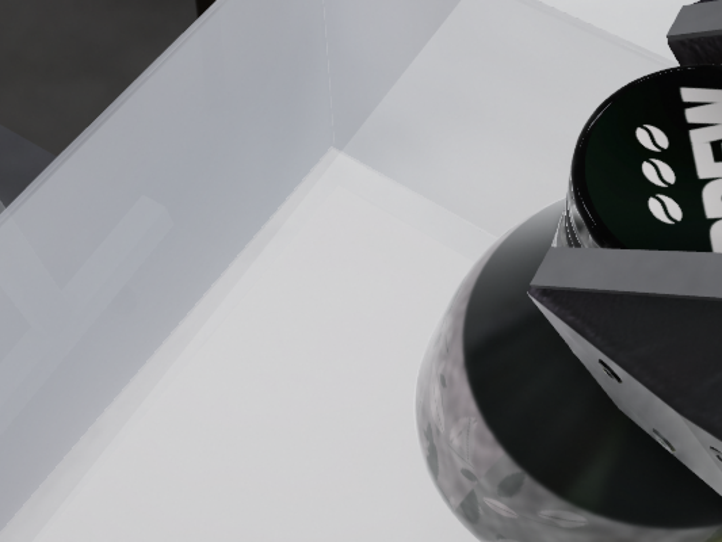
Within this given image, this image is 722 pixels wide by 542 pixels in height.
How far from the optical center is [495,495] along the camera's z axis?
7.28 inches

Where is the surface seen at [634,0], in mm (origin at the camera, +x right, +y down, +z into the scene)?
(83, -82, 353)

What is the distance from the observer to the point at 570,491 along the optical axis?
0.174 m

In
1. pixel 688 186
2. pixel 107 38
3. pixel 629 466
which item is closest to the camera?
pixel 688 186

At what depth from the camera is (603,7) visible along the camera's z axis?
1.158 feet

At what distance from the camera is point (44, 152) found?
132.9cm

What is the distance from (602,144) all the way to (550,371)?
3.9cm

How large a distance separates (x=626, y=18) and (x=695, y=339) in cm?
24.7

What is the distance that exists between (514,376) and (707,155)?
49 mm

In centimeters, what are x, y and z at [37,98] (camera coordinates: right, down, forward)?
(-38.2, -20.4, 136.9)

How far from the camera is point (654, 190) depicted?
145 millimetres

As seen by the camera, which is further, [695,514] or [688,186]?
[695,514]

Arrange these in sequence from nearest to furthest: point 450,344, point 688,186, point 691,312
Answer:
1. point 691,312
2. point 688,186
3. point 450,344

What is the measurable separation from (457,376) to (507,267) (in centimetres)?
1.9

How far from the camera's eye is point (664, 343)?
0.124 metres

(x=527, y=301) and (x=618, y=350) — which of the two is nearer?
(x=618, y=350)

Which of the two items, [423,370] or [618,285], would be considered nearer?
[618,285]

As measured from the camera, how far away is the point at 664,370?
12.2 cm

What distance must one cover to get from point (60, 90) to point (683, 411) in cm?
133.3

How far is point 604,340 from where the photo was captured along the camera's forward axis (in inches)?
5.09

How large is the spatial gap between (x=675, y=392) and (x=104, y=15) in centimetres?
138.7

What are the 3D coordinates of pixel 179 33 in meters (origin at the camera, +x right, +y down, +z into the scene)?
(-0.219, -0.286, 1.398)

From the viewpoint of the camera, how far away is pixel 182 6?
141.8 cm
